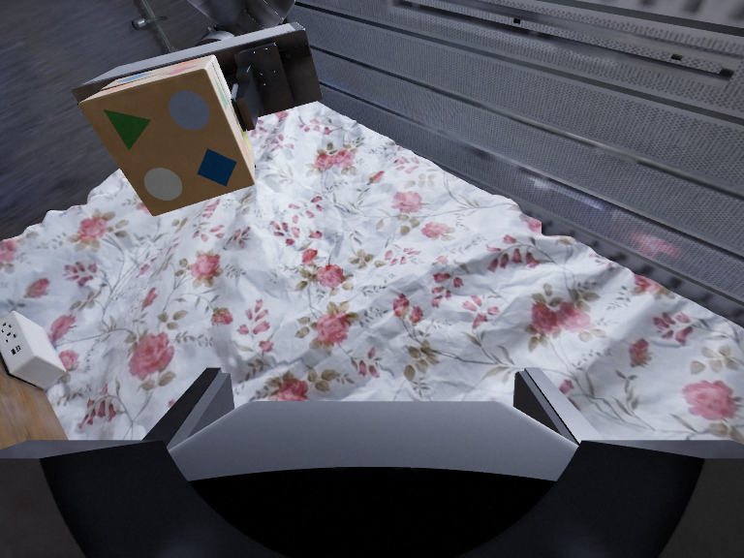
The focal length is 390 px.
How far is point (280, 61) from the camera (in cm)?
24.4
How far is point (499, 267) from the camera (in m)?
0.678
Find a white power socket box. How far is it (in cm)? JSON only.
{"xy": [40, 365], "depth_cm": 65.8}
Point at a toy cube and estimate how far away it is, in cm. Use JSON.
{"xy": [171, 134], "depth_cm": 15.9}
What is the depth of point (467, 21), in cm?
134.0
